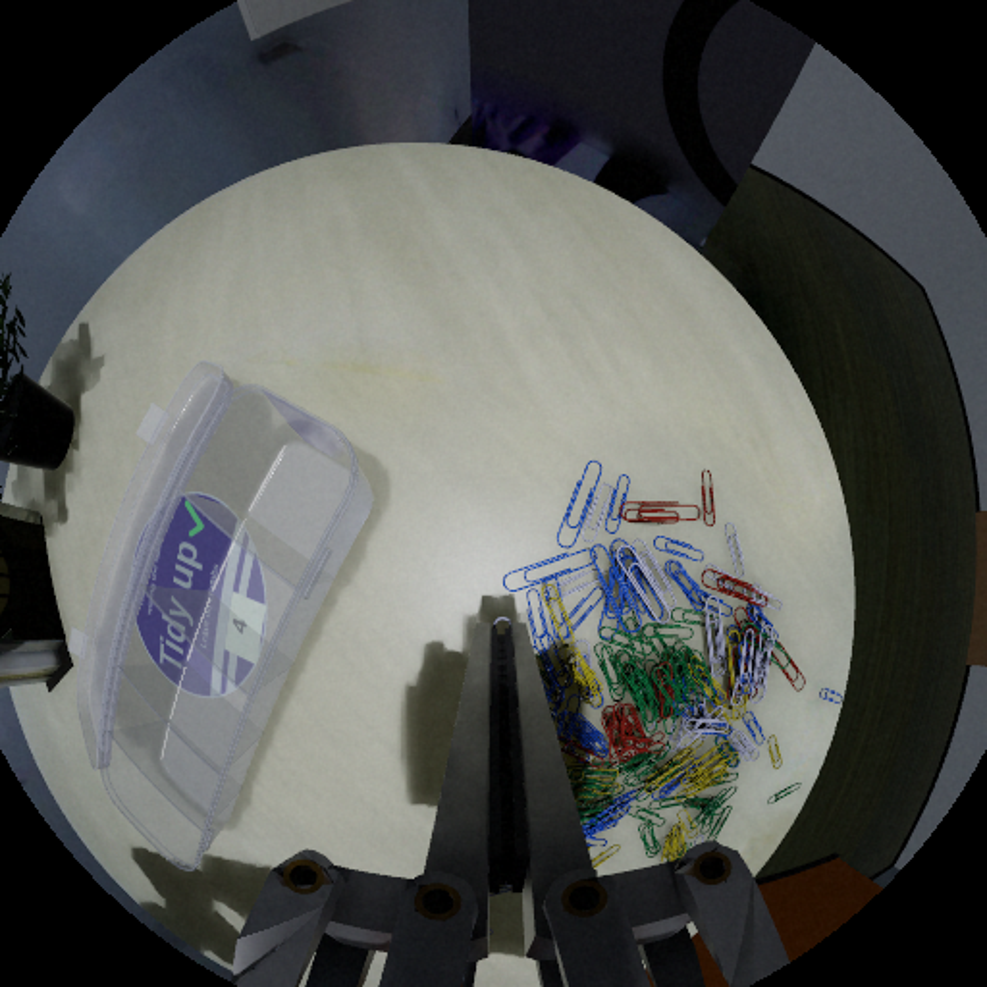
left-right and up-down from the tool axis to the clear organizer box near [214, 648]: Left 12.8 cm, down 2.3 cm
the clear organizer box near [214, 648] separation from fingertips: 13.1 cm
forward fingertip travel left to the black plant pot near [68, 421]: 10.3 cm
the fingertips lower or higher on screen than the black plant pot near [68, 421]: Lower
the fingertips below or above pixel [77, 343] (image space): Below
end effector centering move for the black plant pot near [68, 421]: Left 39.7 cm, up 9.9 cm
